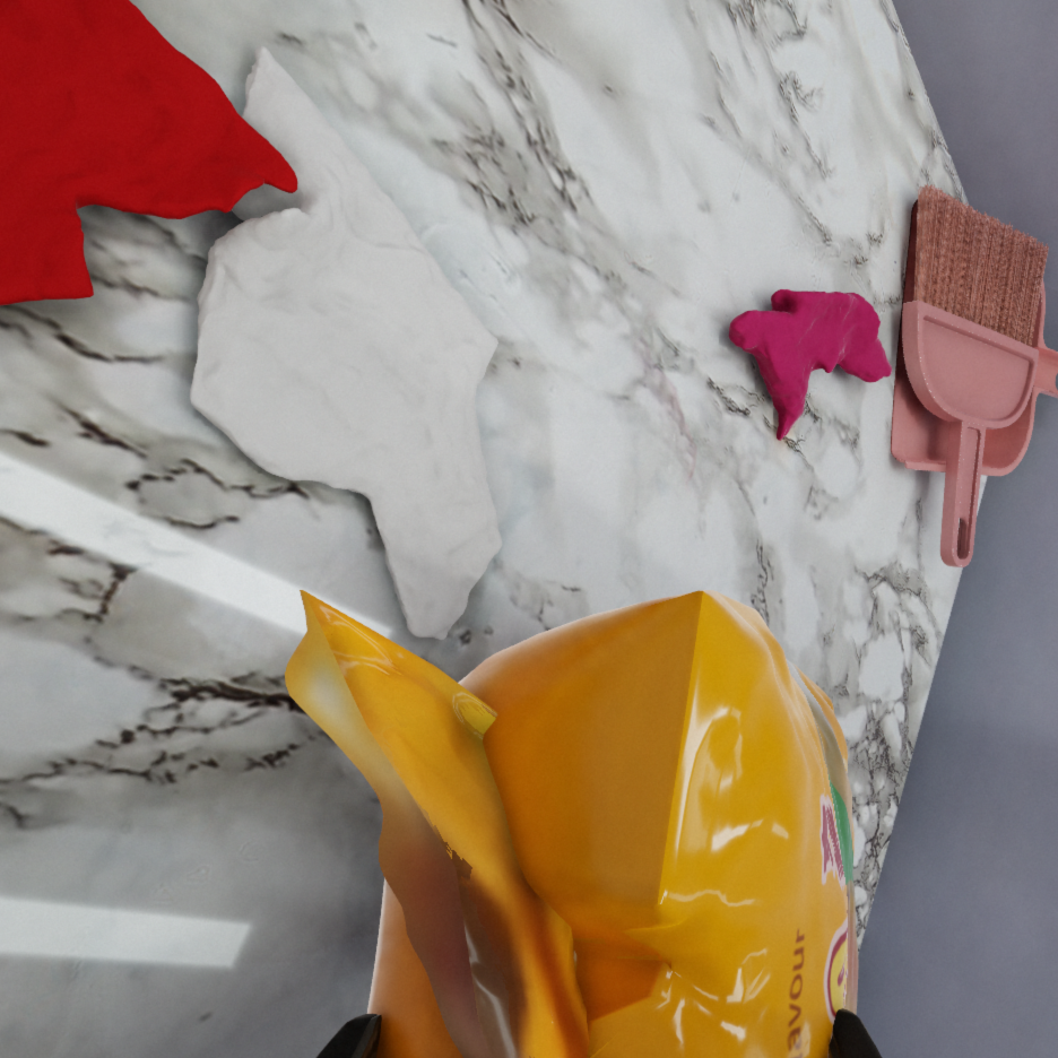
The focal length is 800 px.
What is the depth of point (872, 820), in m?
0.45
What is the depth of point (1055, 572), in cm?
53.9
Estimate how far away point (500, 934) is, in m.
0.09
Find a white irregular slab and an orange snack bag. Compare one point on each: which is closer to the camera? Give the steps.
White irregular slab: at (384, 417), depth: about 19.5 cm
Orange snack bag: at (571, 1017), depth: about 9.8 cm
Depths: 9.8 < 19.5
Closer to the camera: orange snack bag
